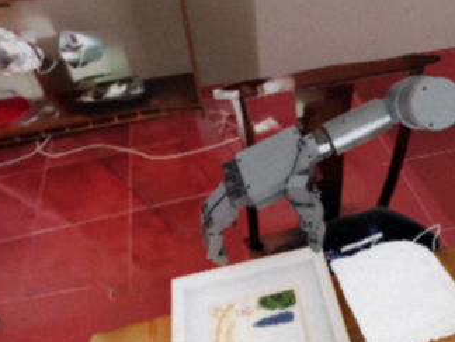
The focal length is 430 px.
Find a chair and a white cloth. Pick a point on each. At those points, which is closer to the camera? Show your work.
Chair: at (334, 96), depth ≈ 90.2 cm
White cloth: at (406, 290), depth ≈ 73.3 cm
Comparison: 73.3 < 90.2
Closer to the camera: white cloth
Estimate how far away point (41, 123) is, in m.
2.097
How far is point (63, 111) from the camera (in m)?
2.157
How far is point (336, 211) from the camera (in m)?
1.166
